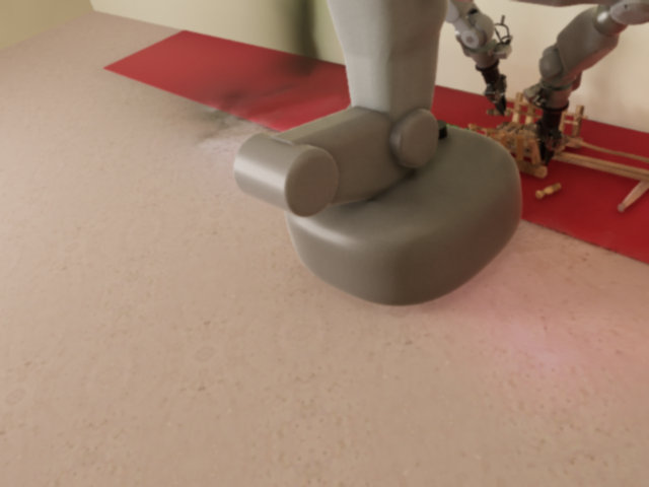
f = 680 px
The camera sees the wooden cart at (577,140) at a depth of 2.02 metres.
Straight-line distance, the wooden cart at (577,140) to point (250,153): 1.07 metres.
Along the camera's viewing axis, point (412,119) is 1.56 metres out.
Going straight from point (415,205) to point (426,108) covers 0.24 metres.
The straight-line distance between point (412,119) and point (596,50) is 0.42 metres.
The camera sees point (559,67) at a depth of 1.64 metres.
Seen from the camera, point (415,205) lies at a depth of 1.57 metres.
